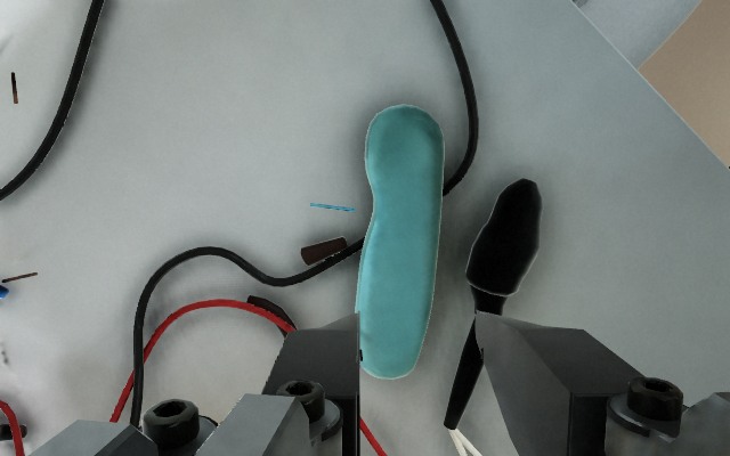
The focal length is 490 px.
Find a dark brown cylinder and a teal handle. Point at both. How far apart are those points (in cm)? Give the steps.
Dark brown cylinder: at (315, 251), depth ≈ 17.8 cm
Teal handle: at (400, 141), depth ≈ 15.3 cm
Offset in the image plane ≈ 4.6 cm
Depth offset = 17.8 - 15.3 = 2.5 cm
Distance = √(offset in the image plane² + depth offset²) = √(4.6² + 2.5²) = 5.2 cm
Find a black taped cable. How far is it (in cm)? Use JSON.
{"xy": [517, 235], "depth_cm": 15.9}
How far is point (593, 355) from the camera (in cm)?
7.5
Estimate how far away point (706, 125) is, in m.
1.027
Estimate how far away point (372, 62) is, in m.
0.170
